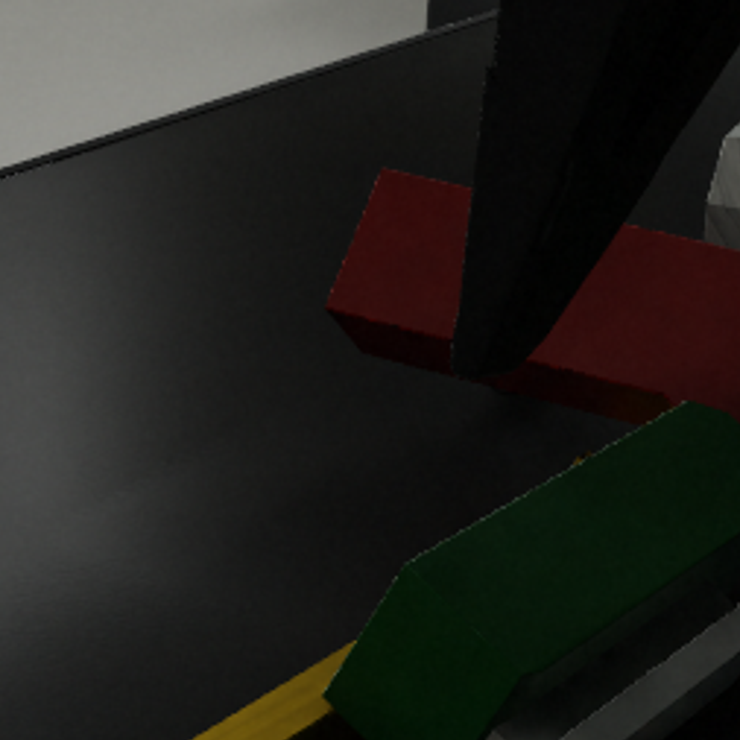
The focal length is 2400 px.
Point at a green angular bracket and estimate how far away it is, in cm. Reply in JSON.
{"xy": [495, 615], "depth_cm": 24.9}
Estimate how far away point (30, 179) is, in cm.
43.4
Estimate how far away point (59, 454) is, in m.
0.33
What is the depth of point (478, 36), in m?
0.56
